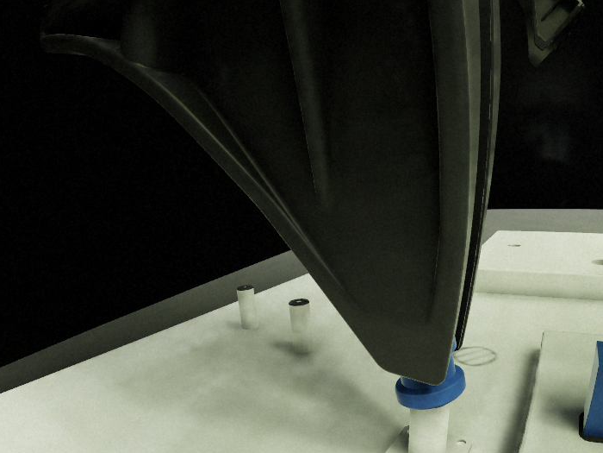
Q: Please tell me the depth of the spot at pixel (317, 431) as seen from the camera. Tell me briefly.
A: The depth is 90 mm.
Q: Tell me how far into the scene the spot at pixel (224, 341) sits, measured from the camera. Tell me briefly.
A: Somewhere near 160 mm.
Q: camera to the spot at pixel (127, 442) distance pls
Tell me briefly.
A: Somewhere near 87 mm.
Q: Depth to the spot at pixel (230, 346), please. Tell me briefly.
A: That's 154 mm.
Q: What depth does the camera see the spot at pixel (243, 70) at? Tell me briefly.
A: Approximately 69 mm.
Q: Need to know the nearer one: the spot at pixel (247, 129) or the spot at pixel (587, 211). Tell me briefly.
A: The closer one is the spot at pixel (247, 129).
